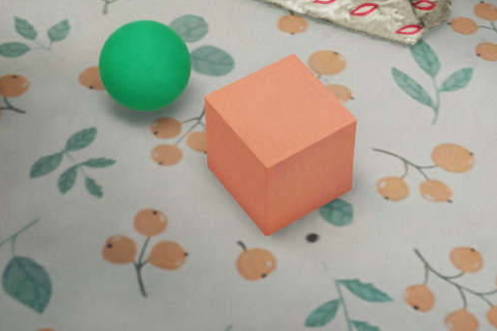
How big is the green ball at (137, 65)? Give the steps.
True size ≈ 6.2 cm
Edges: (98, 65), (191, 65)
Size in pixels = 191 − 98 = 93 px
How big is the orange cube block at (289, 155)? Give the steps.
True size ≈ 9.6 cm
Edges: (245, 76), (318, 207)
Size in pixels = √((318 − 245)² + (207 − 76)²) = 150 px
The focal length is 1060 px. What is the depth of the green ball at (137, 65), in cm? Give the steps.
Distance from the camera = focal length × true size / size in pixels = 1060 × 6.2 / 93 = 70.7 cm
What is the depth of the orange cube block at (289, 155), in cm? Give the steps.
Distance from the camera = focal length × true size / size in pixels = 1060 × 9.6 / 150 = 67.8 cm
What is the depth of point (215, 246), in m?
0.66
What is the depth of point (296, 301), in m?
0.63
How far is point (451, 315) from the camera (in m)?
0.63
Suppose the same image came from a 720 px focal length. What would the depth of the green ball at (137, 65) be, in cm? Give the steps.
Distance from the camera = focal length × true size / size in pixels = 720 × 6.2 / 93 = 48.0 cm
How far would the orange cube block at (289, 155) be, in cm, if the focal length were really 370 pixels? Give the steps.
Distance from the camera = focal length × true size / size in pixels = 370 × 9.6 / 150 = 23.7 cm
